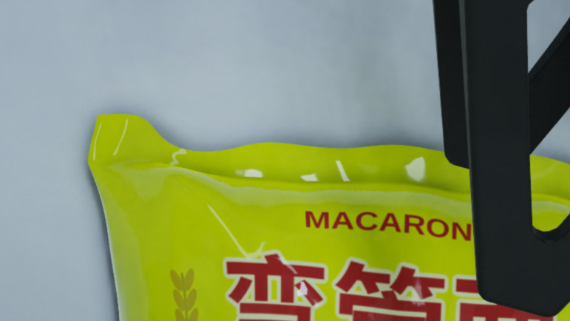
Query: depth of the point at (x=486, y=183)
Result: ~38.2 cm.
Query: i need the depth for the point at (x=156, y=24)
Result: ~55.9 cm.
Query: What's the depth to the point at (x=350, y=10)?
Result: ~56.1 cm.
